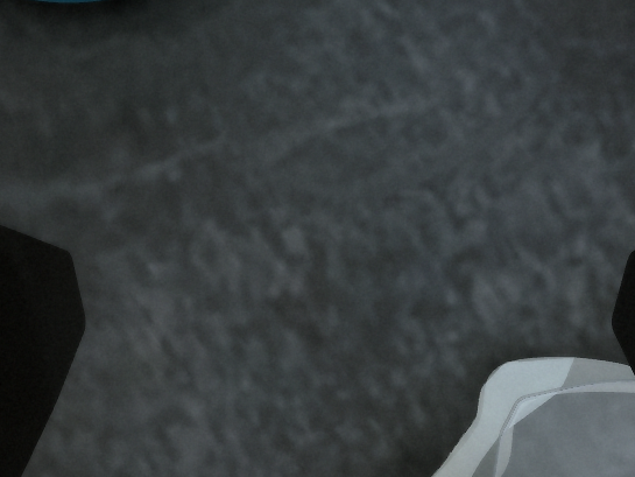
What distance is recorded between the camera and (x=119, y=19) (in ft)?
0.46

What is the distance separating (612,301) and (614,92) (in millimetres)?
39

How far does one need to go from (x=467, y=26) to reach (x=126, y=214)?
71 mm

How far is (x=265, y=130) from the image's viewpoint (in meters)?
0.14

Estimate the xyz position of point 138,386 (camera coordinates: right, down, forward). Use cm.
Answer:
(-3.5, 2.9, 14.8)

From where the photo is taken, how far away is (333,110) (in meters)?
0.14

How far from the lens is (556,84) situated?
140 millimetres

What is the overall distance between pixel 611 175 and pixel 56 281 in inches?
4.02

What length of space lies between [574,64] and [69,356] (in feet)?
0.33

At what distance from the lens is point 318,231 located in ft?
0.48

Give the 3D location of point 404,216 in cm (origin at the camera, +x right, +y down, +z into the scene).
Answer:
(1.7, -0.4, 14.5)

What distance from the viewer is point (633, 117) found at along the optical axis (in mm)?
139

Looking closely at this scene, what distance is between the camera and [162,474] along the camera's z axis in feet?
0.49

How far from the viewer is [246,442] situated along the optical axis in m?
0.15

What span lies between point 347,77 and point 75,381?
0.256 feet

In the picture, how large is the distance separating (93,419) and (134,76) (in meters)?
0.07

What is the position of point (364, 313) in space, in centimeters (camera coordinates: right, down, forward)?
(0.9, 1.4, 14.6)

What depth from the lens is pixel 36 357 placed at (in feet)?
0.27
